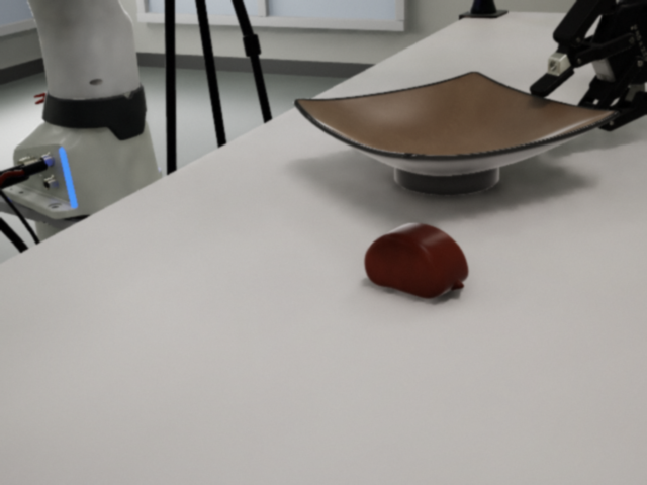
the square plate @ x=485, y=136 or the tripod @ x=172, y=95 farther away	The tripod
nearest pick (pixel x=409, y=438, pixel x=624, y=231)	Pixel x=409, y=438
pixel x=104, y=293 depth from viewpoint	24.1 in
